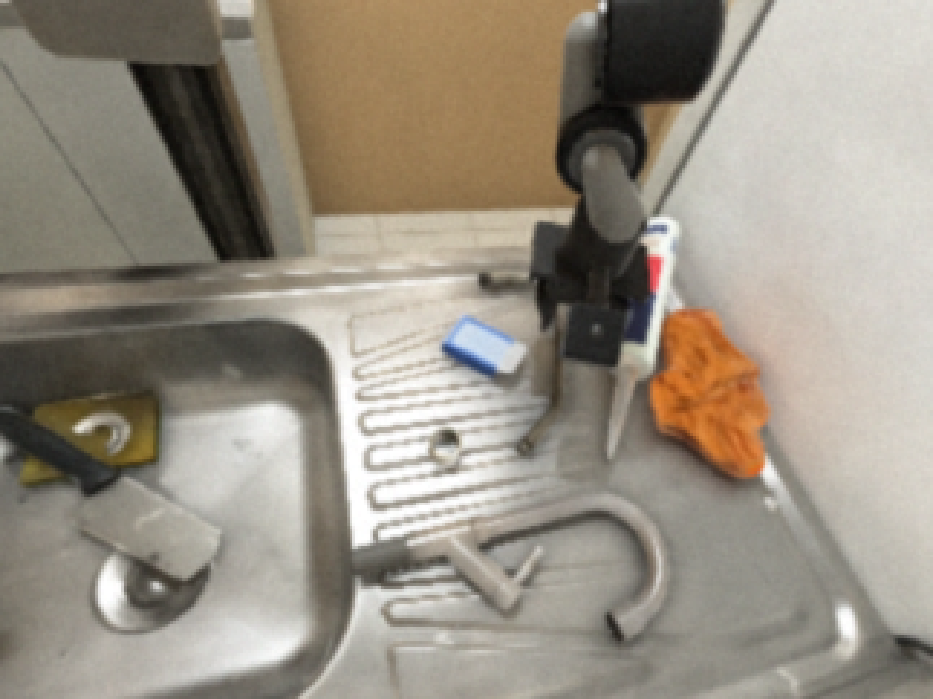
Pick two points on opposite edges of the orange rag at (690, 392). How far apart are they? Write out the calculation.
Actual span ≈ 11.2 cm
Endpoints: (650, 392), (761, 392)
Span in pixels = 761 − 650 = 111 px
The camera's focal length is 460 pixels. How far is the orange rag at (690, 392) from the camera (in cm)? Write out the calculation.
Distance = focal length × actual span ÷ span in pixels = 460 × 11.2 ÷ 111 = 46.4 cm
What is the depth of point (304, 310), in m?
0.473
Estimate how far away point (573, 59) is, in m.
0.261
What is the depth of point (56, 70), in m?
0.795
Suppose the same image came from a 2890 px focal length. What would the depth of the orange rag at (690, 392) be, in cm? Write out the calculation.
Distance = focal length × actual span ÷ span in pixels = 2890 × 11.2 ÷ 111 = 291.6 cm
